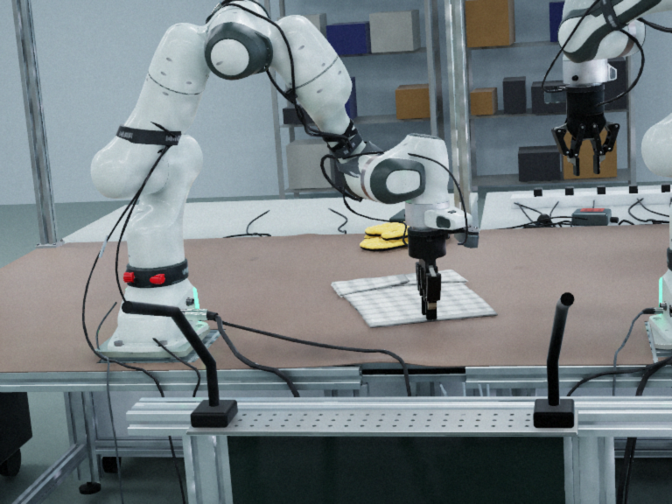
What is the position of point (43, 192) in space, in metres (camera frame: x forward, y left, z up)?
(3.570, 0.820, 0.168)

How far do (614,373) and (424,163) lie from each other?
55.3 cm

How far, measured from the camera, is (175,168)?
8.115ft

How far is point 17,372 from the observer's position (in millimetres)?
2418

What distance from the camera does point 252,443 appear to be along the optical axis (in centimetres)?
210.7

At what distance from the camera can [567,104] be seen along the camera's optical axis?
100.95 inches

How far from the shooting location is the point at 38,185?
140.51 inches

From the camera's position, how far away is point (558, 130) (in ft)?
8.392

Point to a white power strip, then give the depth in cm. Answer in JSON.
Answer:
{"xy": [650, 197], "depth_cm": 363.4}

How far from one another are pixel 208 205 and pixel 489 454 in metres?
2.268

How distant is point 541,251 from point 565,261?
126 mm

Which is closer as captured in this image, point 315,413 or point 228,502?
point 315,413

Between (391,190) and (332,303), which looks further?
(332,303)

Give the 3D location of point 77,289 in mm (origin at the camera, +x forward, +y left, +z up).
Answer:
(3061, 621, -89)

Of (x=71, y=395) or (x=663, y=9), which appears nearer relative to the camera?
(x=663, y=9)

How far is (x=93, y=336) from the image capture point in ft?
8.625

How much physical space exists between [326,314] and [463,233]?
362 millimetres

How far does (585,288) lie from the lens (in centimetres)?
273.7
